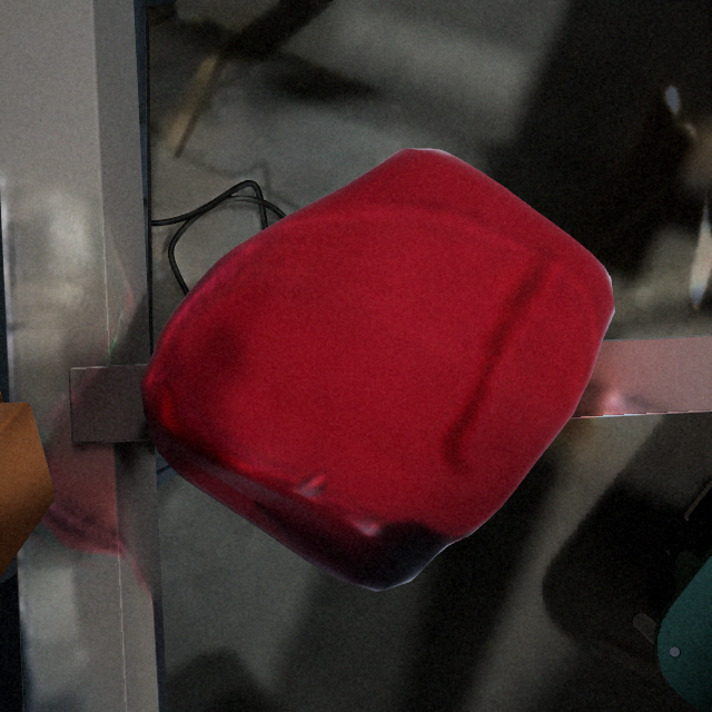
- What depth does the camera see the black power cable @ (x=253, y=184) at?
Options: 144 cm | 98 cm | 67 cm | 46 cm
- 98 cm
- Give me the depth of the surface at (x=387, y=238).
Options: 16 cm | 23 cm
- 23 cm
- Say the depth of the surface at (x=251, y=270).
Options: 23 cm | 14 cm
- 23 cm
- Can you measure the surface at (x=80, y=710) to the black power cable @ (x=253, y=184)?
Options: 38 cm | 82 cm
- 82 cm
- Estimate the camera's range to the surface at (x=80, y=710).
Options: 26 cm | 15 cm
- 26 cm
